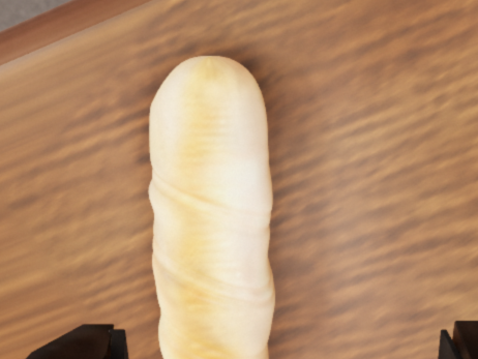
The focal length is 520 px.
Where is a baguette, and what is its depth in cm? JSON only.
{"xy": [199, 334], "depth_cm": 13.5}
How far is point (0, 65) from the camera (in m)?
0.139
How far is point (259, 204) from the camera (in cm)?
12.9
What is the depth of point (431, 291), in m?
0.162
